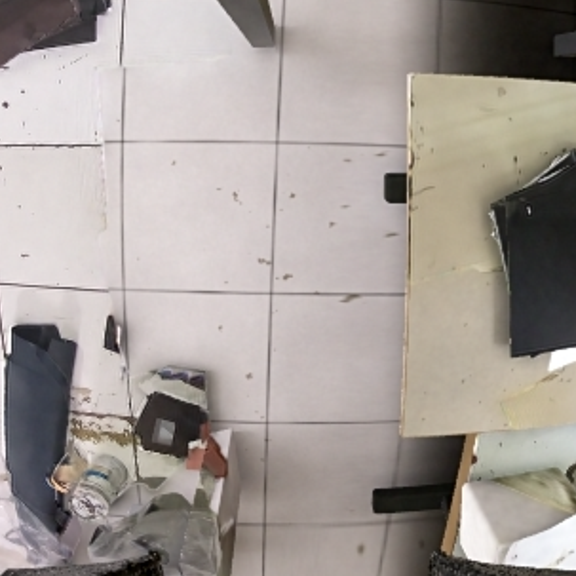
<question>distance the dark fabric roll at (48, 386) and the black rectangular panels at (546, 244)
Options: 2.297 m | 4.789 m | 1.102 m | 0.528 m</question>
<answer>1.102 m</answer>
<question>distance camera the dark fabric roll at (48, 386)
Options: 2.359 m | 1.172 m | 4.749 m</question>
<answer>1.172 m</answer>
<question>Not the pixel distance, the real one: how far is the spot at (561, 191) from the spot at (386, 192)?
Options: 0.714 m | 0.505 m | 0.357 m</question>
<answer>0.714 m</answer>
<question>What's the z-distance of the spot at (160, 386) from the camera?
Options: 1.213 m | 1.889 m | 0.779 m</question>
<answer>1.213 m</answer>
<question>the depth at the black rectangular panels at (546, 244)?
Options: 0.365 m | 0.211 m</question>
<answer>0.365 m</answer>
